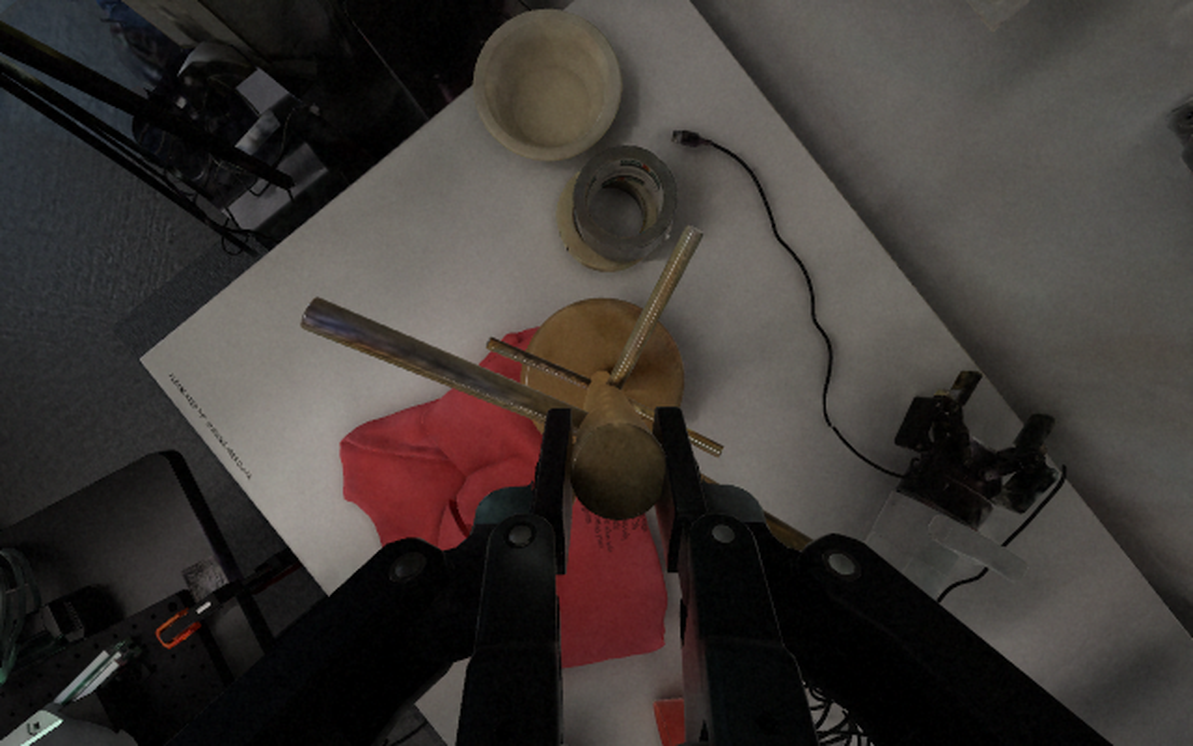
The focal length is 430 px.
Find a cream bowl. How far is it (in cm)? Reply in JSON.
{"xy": [552, 112], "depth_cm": 49.7}
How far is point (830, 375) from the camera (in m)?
0.491
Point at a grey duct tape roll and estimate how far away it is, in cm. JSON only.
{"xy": [645, 163], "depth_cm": 42.5}
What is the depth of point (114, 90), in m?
0.530
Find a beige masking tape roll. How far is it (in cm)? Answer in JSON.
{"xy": [576, 248], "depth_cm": 47.7}
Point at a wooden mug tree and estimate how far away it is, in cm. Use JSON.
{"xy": [595, 360], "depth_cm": 43.1}
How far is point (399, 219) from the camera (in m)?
0.503
